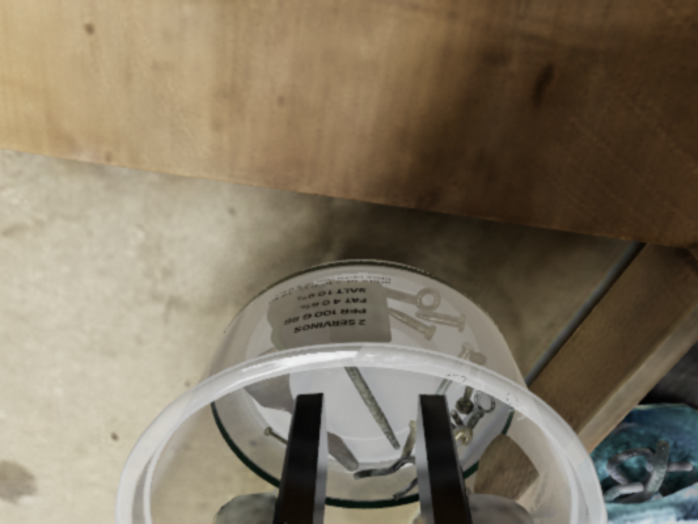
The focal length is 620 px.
Of the point at <453, 122> and the steel pin at <383, 423>, the more remote from the camera is the steel pin at <383, 423>.
Judging by eye, the point at <496, 34> is 14 cm from the camera.
Given the point at <106, 241> and the point at <214, 66>, the farther one from the lens is the point at <106, 241>.
Measured from the camera, the point at <622, 518> is 18 cm away.
When the point at <328, 126> and the point at <257, 218> are compared by distance to the camera, the closer is the point at <328, 126>.
The estimated distance from the steel pin at <383, 423> to the point at <257, 218> is 8 cm.
